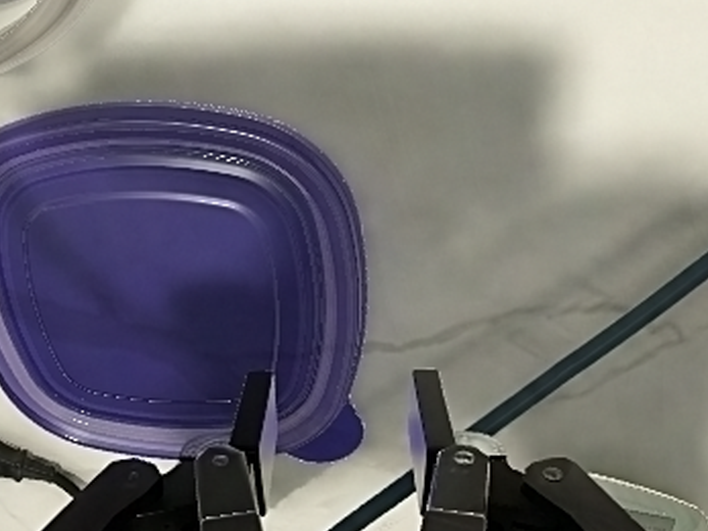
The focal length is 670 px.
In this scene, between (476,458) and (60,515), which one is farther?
(476,458)

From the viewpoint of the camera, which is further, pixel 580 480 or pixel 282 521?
pixel 282 521

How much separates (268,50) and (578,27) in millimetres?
101

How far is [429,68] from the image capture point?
212mm

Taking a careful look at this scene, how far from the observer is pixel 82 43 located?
0.204 meters

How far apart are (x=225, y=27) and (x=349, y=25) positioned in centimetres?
4.0

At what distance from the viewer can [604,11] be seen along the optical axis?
0.656 ft

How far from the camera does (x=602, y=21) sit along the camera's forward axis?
7.95 inches

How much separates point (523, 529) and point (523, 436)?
0.598 ft

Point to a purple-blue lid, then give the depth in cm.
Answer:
(186,231), 24.1 cm

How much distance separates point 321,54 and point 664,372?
0.208 m

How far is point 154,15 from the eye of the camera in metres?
0.200

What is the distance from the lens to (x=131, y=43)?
205 millimetres

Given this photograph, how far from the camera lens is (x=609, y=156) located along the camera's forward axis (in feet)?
0.750

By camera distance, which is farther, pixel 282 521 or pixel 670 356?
pixel 282 521

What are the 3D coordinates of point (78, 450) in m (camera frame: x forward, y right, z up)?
(0.310, -0.140, -0.092)

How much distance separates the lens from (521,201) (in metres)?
0.239

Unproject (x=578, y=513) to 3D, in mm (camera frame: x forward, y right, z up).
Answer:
(118, 44, -47)
